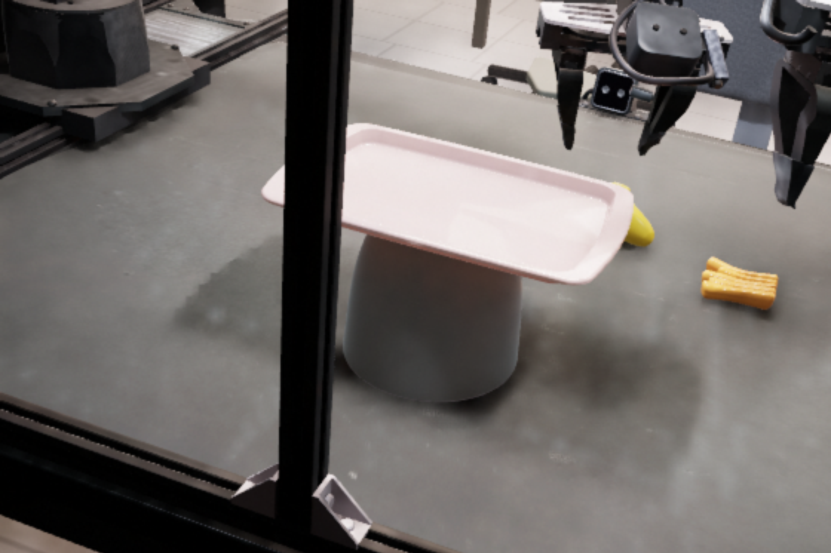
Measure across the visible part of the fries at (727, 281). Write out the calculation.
Real span ~ 5.9 cm
Endpoints: (701, 276), (775, 290)
Apparent span = sqrt((775 - 701)**2 + (290 - 276)**2) = 75 px
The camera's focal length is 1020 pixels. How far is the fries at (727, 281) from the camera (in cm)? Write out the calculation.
Distance = focal length * real span / apparent span = 1020 * 5.9 / 75 = 80.2 cm
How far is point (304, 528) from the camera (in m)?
0.538
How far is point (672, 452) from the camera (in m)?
0.655
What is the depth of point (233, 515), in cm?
55.8
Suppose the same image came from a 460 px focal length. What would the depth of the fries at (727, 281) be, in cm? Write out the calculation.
Distance = focal length * real span / apparent span = 460 * 5.9 / 75 = 36.2 cm
